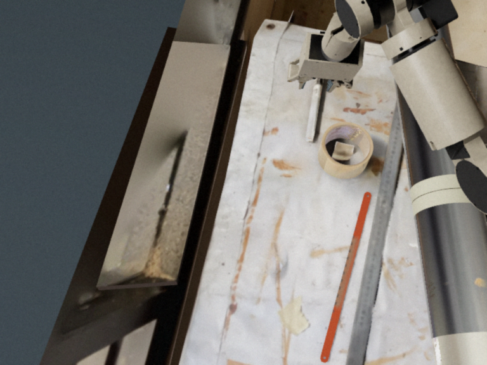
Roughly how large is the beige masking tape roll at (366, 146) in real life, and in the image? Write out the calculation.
Real size ≈ 9.8 cm
Edges: (336, 177), (354, 123)
Apparent size = √((354 - 336)² + (177 - 123)²) = 57 px
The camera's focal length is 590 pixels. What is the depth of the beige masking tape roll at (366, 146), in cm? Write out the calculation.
Depth = focal length × real size / apparent size = 590 × 9.8 / 57 = 101.4 cm
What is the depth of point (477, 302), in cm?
82.8
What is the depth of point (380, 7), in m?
0.660
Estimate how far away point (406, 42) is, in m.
0.662
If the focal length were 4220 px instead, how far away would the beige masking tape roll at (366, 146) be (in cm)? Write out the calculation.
Depth = focal length × real size / apparent size = 4220 × 9.8 / 57 = 725.5 cm
